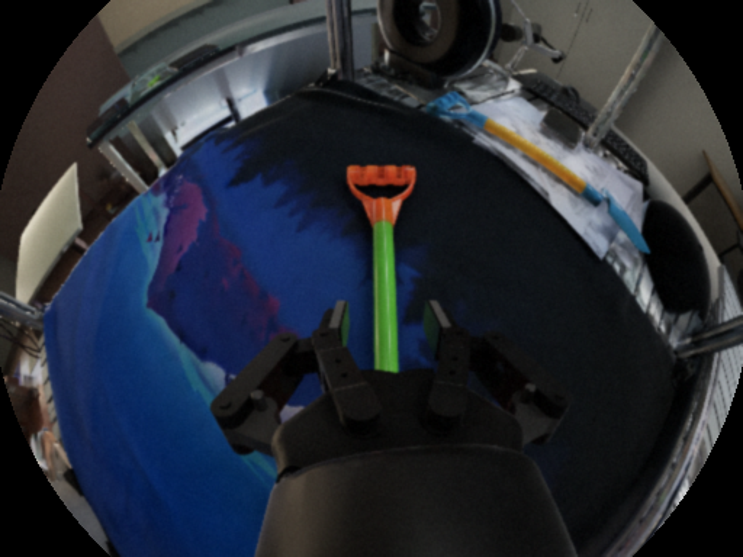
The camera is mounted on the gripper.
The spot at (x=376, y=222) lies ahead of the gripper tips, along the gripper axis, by 102 mm.
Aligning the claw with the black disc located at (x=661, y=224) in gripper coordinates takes 431 mm to the right and 85 mm up.
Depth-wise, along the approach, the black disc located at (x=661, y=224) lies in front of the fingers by 83 mm.
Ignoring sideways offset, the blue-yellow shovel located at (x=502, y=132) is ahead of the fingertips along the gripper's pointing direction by 207 mm.
